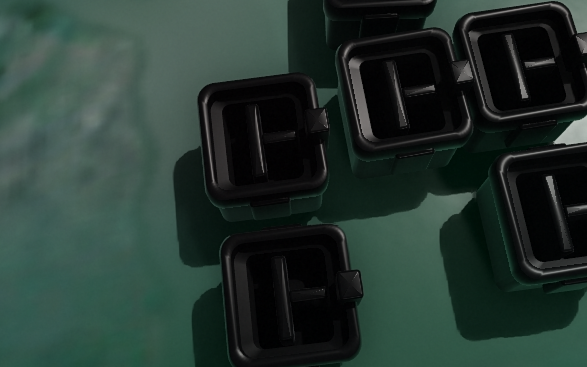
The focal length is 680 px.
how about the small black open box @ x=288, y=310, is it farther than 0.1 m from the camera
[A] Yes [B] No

[A] Yes

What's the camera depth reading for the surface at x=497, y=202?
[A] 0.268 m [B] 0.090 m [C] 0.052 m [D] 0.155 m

[D] 0.155 m

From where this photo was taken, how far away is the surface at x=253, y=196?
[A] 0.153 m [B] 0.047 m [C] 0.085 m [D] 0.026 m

[A] 0.153 m

